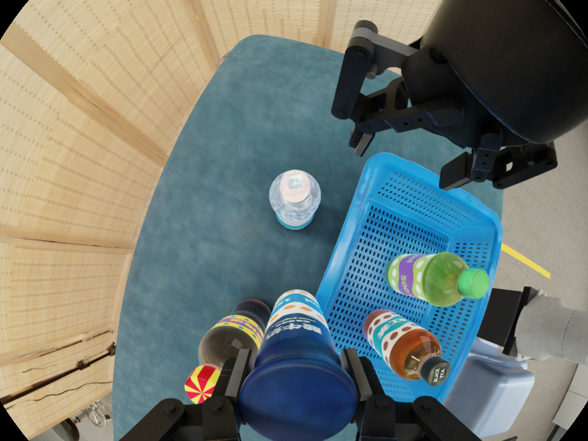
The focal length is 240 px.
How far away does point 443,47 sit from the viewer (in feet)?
0.187

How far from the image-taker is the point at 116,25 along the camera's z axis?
402 mm

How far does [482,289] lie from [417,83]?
0.658ft

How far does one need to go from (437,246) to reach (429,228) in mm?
37

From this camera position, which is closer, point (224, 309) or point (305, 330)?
point (305, 330)

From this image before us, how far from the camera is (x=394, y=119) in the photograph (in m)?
0.109

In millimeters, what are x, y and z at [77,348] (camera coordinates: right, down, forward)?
(-1087, 645, 713)

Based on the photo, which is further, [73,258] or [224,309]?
[73,258]

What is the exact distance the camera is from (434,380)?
0.168 meters

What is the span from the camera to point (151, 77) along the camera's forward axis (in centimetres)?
68.0

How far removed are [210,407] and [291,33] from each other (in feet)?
3.489

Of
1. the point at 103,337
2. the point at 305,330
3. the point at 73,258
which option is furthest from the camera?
the point at 103,337

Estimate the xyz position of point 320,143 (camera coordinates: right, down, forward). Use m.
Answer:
(0.048, -0.138, 0.411)

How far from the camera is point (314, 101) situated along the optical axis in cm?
42.5

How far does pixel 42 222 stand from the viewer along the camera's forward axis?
0.492 meters

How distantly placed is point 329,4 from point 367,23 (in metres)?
0.841

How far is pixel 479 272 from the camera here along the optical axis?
0.576 ft

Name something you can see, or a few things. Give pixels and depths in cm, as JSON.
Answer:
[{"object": "blue basket", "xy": [375, 174], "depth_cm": 31.5}, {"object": "brown tea bottle", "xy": [402, 357], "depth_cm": 21.0}, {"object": "green bottle", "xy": [444, 276], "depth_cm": 21.2}]
